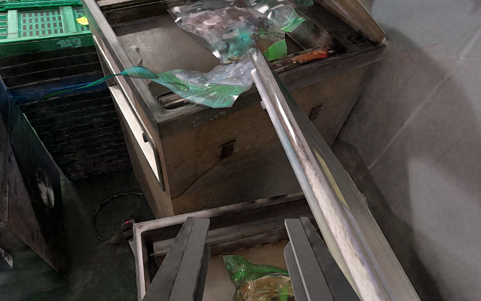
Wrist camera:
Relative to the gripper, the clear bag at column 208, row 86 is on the left.
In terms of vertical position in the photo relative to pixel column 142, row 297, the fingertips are further up.
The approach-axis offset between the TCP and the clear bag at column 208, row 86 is 39.9 cm.
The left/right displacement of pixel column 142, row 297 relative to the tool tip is 16.9 cm left.
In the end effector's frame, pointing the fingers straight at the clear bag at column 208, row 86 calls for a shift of 6.0 cm left and 7.0 cm up.
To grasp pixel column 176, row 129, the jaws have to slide left.
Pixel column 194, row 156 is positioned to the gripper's left.
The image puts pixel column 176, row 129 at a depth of 50.8 cm.
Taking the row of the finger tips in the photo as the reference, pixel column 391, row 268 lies below it.
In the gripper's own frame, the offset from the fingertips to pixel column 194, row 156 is 9.4 cm left, 6.3 cm down and 43.1 cm forward.
